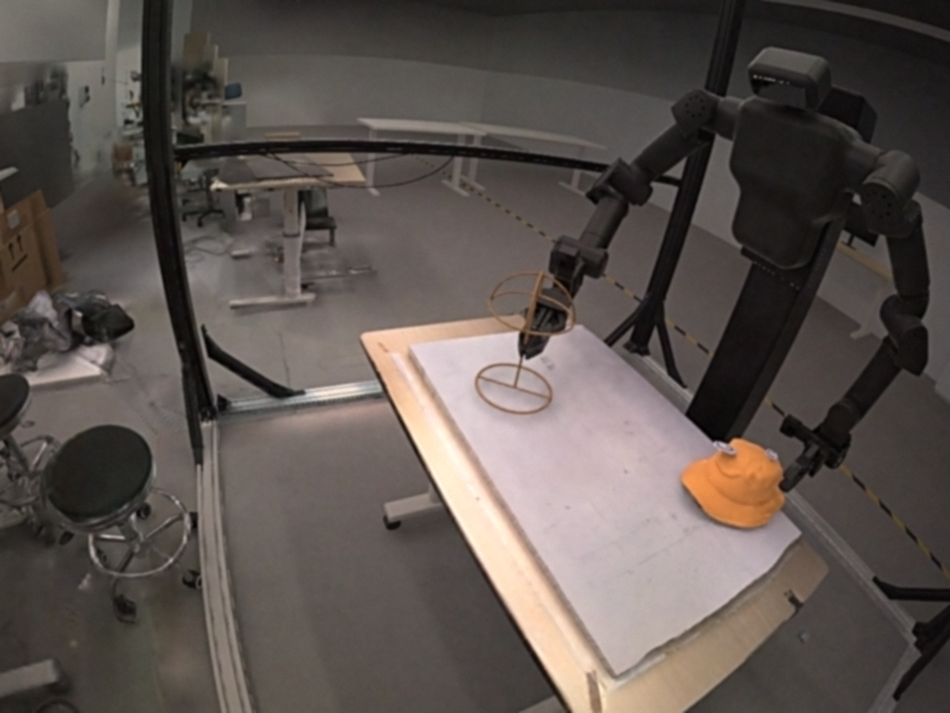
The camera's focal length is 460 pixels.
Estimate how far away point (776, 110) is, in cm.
66.9
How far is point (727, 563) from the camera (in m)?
0.638
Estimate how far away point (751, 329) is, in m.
1.012
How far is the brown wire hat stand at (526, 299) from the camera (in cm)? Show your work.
Actual size ≈ 14.4 cm
Endpoints: (504, 279), (563, 333)
Size in pixels = sqrt((563 - 504)^2 + (333 - 279)^2) = 80 px
Distance = focal length * actual size / size in pixels = 460 * 14.4 / 80 = 82.8 cm
